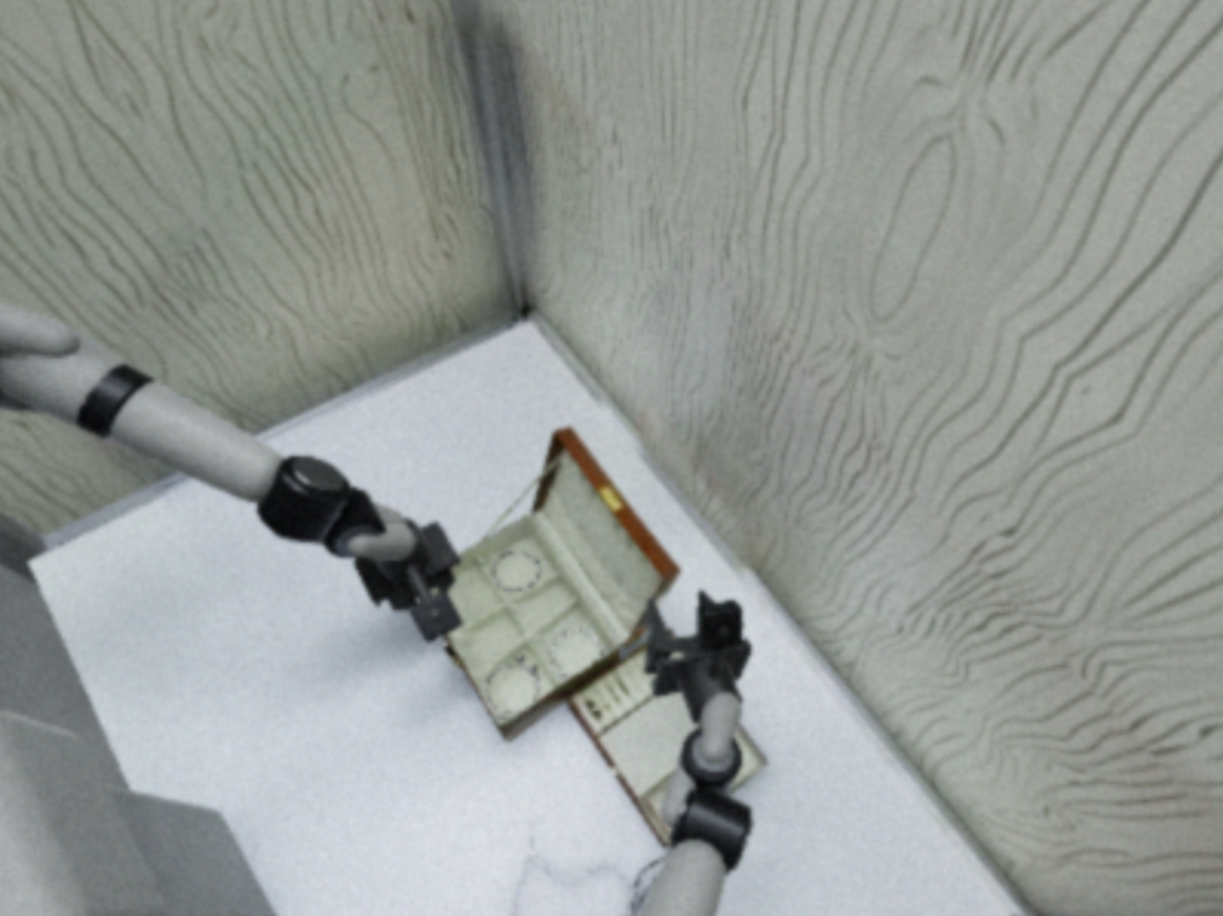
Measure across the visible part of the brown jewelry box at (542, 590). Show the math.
Physical size ~ 25.0 cm
Edge pixels: (493, 525), (604, 670)
Apparent size = sqrt((604 - 493)**2 + (670 - 525)**2) = 183 px
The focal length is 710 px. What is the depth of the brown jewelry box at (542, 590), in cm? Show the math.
Depth = focal length * physical size / apparent size = 710 * 25.0 / 183 = 97.0 cm
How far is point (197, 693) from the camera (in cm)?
88.2
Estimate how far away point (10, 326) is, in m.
0.538
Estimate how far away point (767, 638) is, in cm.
100.6
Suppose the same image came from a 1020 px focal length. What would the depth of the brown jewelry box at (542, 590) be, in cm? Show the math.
Depth = focal length * physical size / apparent size = 1020 * 25.0 / 183 = 139.3 cm
